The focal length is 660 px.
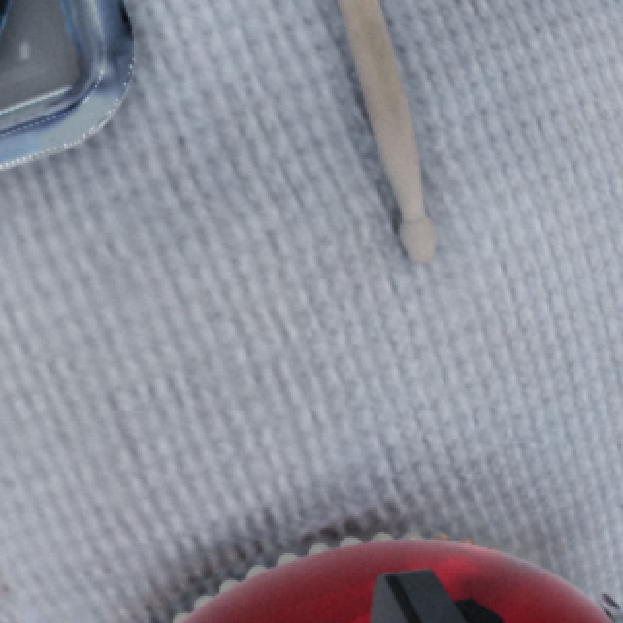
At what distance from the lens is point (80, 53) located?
0.22 m

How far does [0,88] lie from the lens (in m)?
0.22

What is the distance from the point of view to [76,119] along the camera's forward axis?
0.690ft

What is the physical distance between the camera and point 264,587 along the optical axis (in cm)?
22.4

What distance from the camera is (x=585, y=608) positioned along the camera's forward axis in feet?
0.68

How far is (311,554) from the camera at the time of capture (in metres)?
0.26

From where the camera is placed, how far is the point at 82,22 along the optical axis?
0.700 feet

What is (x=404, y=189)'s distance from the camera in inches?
9.37

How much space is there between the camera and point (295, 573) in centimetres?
22.8
